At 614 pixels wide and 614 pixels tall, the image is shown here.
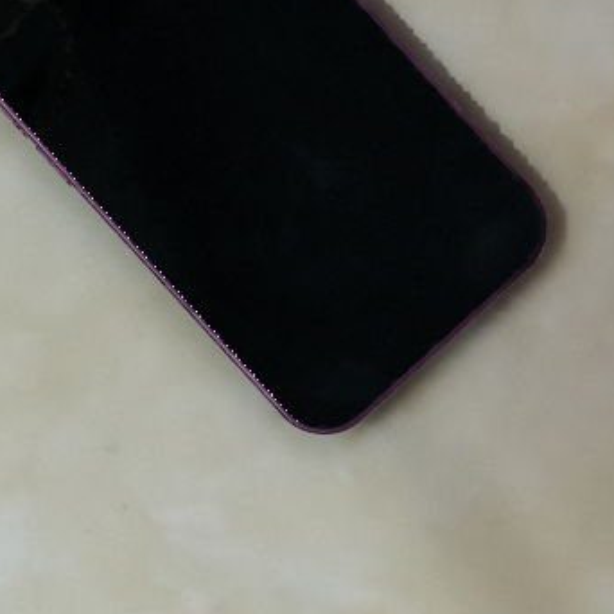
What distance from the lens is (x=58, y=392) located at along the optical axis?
224mm

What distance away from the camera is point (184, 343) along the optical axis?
8.92 inches

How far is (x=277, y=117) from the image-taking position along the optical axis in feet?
0.734

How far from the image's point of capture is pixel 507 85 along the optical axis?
236 mm

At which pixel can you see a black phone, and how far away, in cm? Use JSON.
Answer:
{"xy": [286, 200], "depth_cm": 22.2}

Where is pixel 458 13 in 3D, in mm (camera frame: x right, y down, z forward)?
(33, -63, 237)

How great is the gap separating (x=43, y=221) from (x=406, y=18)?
9.1 cm

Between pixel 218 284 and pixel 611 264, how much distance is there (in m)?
0.086

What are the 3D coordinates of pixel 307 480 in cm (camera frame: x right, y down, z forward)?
(0.0, 3.8, 22.4)

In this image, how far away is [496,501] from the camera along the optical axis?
0.737 feet

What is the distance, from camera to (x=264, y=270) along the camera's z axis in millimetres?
220

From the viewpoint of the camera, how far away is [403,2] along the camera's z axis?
23.7 cm

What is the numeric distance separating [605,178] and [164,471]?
11.6 centimetres

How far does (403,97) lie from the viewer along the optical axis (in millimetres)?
225
